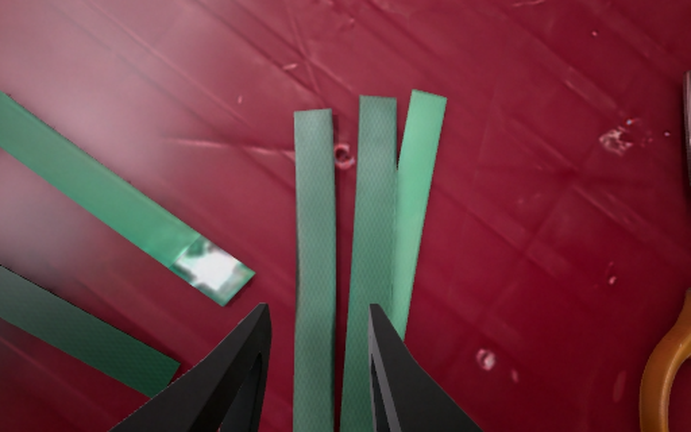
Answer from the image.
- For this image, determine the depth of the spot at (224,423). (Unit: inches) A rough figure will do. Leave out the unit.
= 4
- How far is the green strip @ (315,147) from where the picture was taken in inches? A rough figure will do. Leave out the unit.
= 6
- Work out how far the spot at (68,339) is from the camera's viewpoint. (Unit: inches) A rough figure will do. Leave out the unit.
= 5
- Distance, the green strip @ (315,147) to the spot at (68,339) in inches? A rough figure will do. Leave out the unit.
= 5
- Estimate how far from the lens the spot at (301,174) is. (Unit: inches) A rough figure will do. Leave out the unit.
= 6
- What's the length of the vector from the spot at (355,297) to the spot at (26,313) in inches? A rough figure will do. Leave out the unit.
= 5
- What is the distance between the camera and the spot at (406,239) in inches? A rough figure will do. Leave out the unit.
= 6
